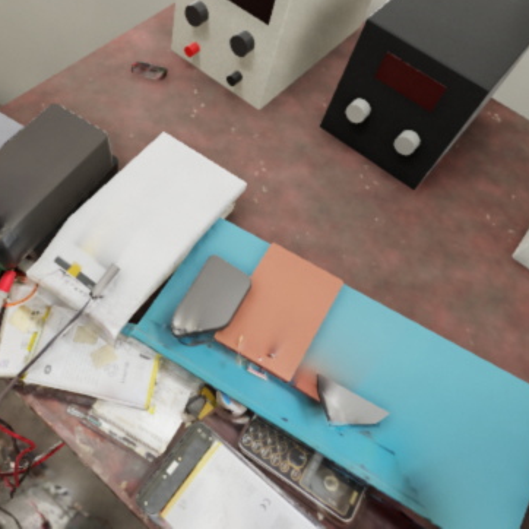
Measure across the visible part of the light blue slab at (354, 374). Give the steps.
True size ≈ 12.4 cm
Edges: (315, 449), (390, 310)
Size in the image = √((390 - 315)² + (449 - 310)²) = 158 px
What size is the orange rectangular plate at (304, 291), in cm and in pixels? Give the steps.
True size ≈ 9.6 cm
Edges: (250, 362), (306, 260)
Size in the image = √((306 - 250)² + (362 - 260)²) = 116 px
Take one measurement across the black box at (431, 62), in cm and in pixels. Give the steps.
True size ≈ 12.2 cm
Edges: (371, 16), (485, 104)
Size in the image = √((485 - 371)² + (104 - 16)²) = 144 px
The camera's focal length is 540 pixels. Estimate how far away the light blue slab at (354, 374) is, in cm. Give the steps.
Distance = focal length × true size / size in the image = 540 × 12.4 / 158 = 42.4 cm
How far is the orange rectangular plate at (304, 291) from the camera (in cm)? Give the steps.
Distance = focal length × true size / size in the image = 540 × 9.6 / 116 = 44.7 cm
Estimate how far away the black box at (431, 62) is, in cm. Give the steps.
Distance = focal length × true size / size in the image = 540 × 12.2 / 144 = 45.8 cm
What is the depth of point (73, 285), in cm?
41.1
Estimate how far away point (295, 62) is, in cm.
57.8
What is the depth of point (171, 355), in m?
0.412
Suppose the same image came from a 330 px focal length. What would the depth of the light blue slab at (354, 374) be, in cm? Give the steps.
Distance = focal length × true size / size in the image = 330 × 12.4 / 158 = 25.9 cm
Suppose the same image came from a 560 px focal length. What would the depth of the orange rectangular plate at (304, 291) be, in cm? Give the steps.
Distance = focal length × true size / size in the image = 560 × 9.6 / 116 = 46.3 cm
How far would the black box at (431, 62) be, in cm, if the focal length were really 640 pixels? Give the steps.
Distance = focal length × true size / size in the image = 640 × 12.2 / 144 = 54.2 cm
